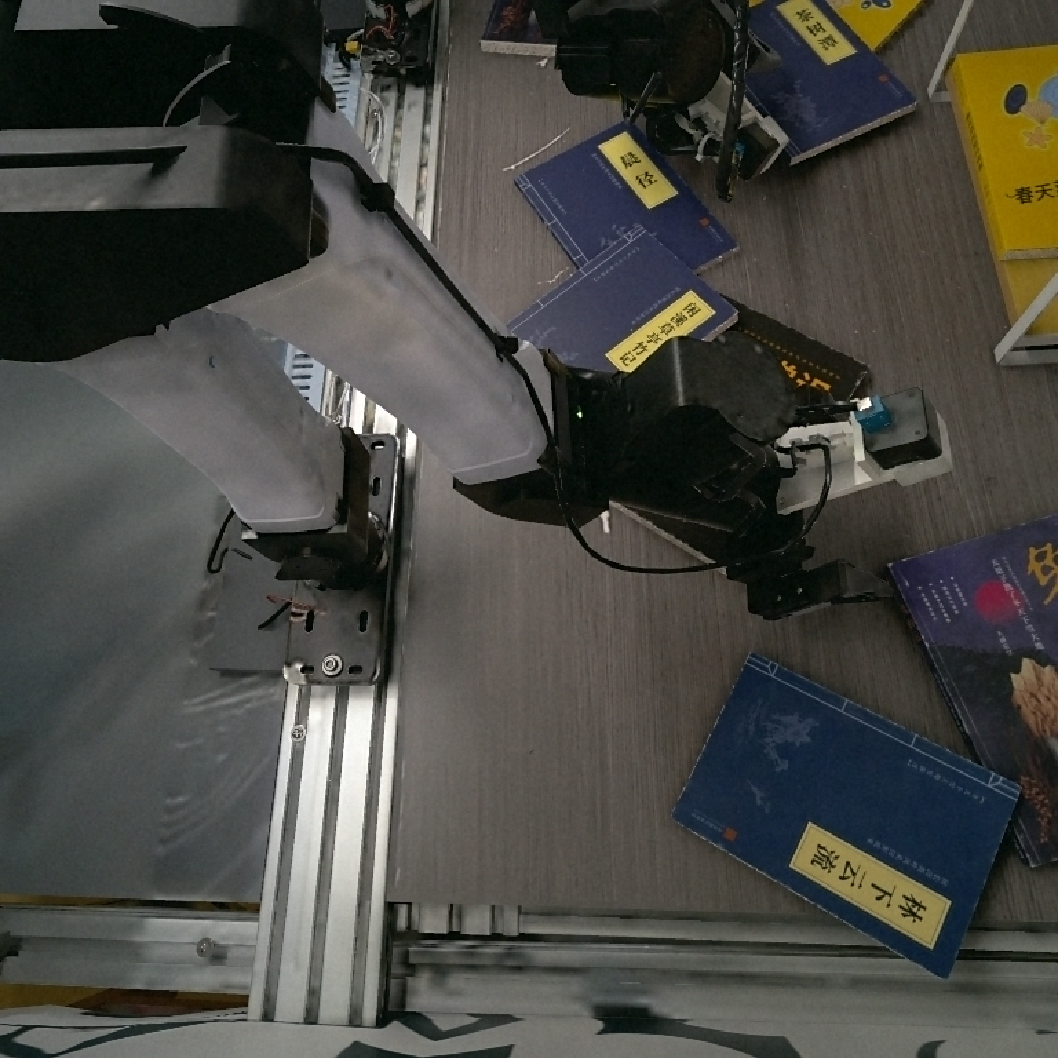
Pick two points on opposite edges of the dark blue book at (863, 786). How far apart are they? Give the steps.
True size ≈ 12.9 cm
Edges: (807, 900), (895, 723)
Apparent size = √((895 - 807)² + (900 - 723)²) = 198 px
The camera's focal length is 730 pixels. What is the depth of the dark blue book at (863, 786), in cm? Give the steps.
Depth = focal length · true size / apparent size = 730 · 12.9 / 198 = 47.6 cm
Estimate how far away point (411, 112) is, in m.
0.749
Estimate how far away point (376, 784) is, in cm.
53.2
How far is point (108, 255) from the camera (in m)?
0.189
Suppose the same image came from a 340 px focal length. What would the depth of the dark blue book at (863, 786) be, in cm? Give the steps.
Depth = focal length · true size / apparent size = 340 · 12.9 / 198 = 22.2 cm
